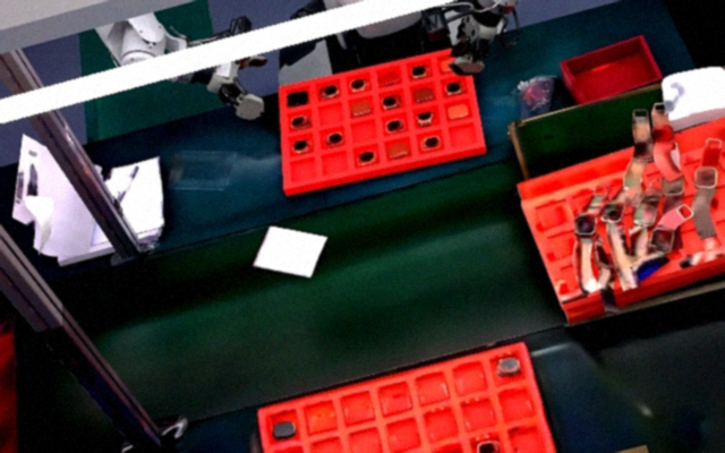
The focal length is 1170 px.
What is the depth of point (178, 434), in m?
2.055
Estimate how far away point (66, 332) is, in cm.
169.5
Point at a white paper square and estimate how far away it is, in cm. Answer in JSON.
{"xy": [275, 247], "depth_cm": 225.3}
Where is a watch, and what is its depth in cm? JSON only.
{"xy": [604, 289], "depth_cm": 191.7}
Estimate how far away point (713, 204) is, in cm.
201.8
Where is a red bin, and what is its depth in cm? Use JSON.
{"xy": [614, 70], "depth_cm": 233.3}
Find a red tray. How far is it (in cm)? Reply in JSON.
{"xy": [555, 215], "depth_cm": 206.7}
